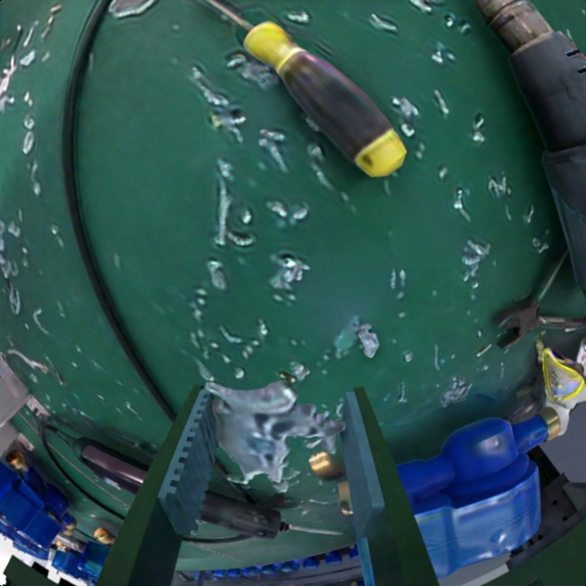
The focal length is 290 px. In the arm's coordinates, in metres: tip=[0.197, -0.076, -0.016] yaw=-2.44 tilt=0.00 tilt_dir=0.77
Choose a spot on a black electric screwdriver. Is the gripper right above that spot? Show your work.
Black electric screwdriver: pixel (249, 520)
Going straight down, the gripper lands at: (283, 328)
Gap right in the image: about -0.032 m
Gap up in the image: about -0.174 m
Image right, in the arm's axes = (cos(yaw), sin(yaw)) = (cos(-2.44), sin(-2.44)) = (-0.764, -0.645)
Image up, in the arm's axes = (-sin(yaw), cos(yaw)) = (0.645, -0.764)
Move = gap right * image right + gap up * image up = -0.032 * (-0.764, -0.645) + (-0.174) * (0.645, -0.764) = (-0.088, 0.154) m
Goal = tip + move = (0.197, -0.076) + (-0.088, 0.154) = (0.109, 0.078) m
Length of the move = sqrt((-0.088)^2 + 0.154^2) = 0.177 m
Lined up (within 0.02 m)? 0.177 >= 0.02, so no
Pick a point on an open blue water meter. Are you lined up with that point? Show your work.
Open blue water meter: pixel (474, 473)
Going straight down, the gripper lands at: (283, 328)
Gap right in the image: about 0.129 m
Gap up in the image: about -0.086 m
Image right, in the arm's axes = (cos(yaw), sin(yaw)) = (cos(-2.44), sin(-2.44)) = (-0.764, -0.645)
Image up, in the arm's axes = (-sin(yaw), cos(yaw)) = (0.645, -0.764)
Move = gap right * image right + gap up * image up = 0.129 * (-0.764, -0.645) + (-0.086) * (0.645, -0.764) = (-0.154, -0.018) m
Goal = tip + move = (0.197, -0.076) + (-0.154, -0.018) = (0.043, -0.094) m
Length of the move = sqrt((-0.154)^2 + (-0.018)^2) = 0.155 m
Lined up (within 0.02 m)? 0.155 >= 0.02, so no
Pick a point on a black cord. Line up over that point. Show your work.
Black cord: pixel (74, 205)
Going straight down, the gripper lands at: (283, 328)
Gap right in the image: about -0.129 m
Gap up in the image: about 0.080 m
Image right, in the arm's axes = (cos(yaw), sin(yaw)) = (cos(-2.44), sin(-2.44)) = (-0.764, -0.645)
Image up, in the arm's axes = (-sin(yaw), cos(yaw)) = (0.645, -0.764)
Move = gap right * image right + gap up * image up = -0.129 * (-0.764, -0.645) + 0.080 * (0.645, -0.764) = (0.150, 0.022) m
Goal = tip + move = (0.197, -0.076) + (0.150, 0.022) = (0.347, -0.054) m
Length of the move = sqrt(0.150^2 + 0.022^2) = 0.152 m
Already lined up (within 0.02 m)? 0.152 >= 0.02, so no
